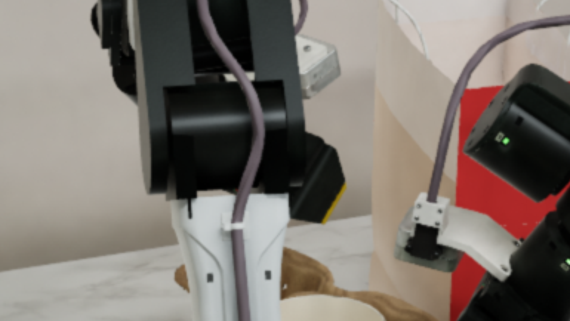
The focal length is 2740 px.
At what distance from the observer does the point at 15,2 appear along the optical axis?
2.226 metres

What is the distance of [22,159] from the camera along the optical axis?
89.79 inches

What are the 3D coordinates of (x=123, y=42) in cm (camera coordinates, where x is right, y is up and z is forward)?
(-10.6, 7.8, 180.4)

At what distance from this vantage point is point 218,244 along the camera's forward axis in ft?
5.079

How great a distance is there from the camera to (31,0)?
87.82 inches

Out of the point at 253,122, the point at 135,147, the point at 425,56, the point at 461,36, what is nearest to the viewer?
the point at 253,122

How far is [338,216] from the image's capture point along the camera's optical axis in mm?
2412

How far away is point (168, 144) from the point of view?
1571mm

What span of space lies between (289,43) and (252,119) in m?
0.054

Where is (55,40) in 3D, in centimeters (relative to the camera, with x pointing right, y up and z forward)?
(-18.9, 9.9, 225.1)

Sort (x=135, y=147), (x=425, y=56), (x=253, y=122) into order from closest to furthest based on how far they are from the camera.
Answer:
1. (x=253, y=122)
2. (x=425, y=56)
3. (x=135, y=147)

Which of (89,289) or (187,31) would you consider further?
(89,289)

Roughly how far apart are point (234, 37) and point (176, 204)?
113mm

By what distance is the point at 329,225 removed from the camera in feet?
7.763

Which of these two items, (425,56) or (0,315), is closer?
(425,56)

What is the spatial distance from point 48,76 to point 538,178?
0.653 metres

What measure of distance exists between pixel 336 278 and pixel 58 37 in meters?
0.304

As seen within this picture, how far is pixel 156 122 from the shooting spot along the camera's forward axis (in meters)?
1.543

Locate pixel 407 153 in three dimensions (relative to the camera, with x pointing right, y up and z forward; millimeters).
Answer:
(92, 6, 2060)

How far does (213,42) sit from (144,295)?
702 mm

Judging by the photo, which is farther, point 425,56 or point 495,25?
point 495,25

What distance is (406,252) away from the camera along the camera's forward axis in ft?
5.812

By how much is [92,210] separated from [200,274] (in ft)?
2.564
